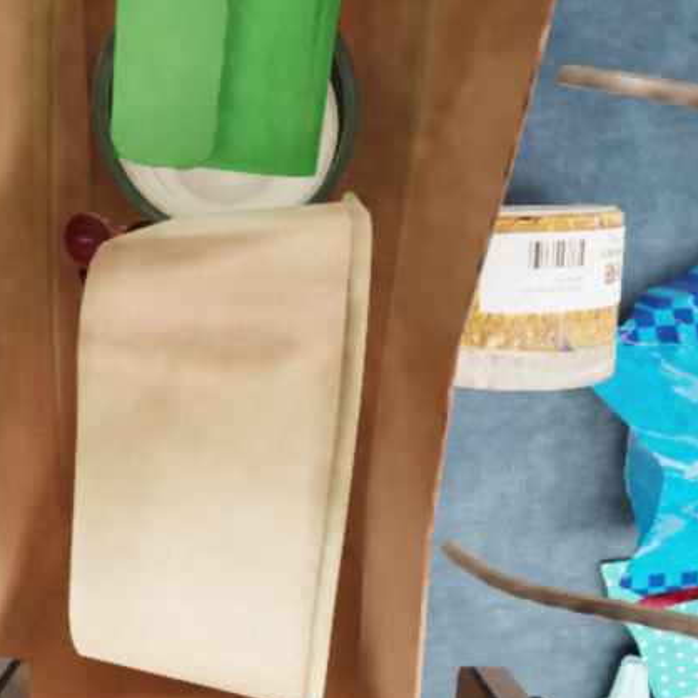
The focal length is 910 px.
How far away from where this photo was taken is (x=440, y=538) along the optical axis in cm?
45.4

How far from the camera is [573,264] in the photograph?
354 mm

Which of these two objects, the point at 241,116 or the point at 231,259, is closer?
the point at 231,259

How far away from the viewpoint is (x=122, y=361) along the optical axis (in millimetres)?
173

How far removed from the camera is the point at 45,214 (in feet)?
0.97

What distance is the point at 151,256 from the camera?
0.597 feet

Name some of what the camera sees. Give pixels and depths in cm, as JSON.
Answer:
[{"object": "light brown bowl", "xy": [249, 536], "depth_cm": 17.6}, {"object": "green block", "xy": [236, 42], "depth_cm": 26.7}]

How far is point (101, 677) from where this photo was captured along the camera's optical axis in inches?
8.93

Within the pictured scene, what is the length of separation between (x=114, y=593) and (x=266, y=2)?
17.1 centimetres

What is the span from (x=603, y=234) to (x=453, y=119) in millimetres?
168

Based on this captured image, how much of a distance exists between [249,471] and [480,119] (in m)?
0.08

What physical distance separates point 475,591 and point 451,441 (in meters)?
0.08

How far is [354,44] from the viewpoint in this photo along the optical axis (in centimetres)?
36.5

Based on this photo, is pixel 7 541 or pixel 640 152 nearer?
pixel 7 541

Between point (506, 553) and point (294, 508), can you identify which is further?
point (506, 553)

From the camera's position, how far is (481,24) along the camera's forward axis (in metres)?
0.20

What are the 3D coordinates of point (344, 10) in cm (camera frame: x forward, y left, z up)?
(39.0, 0.3, 13.7)

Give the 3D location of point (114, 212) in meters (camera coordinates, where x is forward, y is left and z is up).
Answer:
(0.404, 0.105, 0.060)
